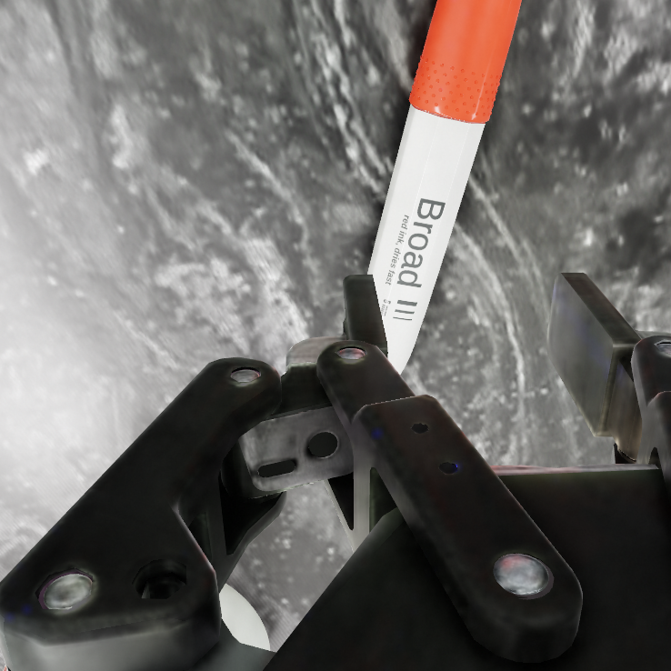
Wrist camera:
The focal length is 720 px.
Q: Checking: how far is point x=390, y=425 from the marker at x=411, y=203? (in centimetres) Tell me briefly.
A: Close to 11.4 centimeters.
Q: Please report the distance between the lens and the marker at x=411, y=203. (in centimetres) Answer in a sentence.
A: It's about 19.8 centimeters away.
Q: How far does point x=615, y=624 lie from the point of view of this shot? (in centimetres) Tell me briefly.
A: Roughly 7.5 centimeters.
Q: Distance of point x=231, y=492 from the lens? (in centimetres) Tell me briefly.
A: Maybe 12.3 centimeters.
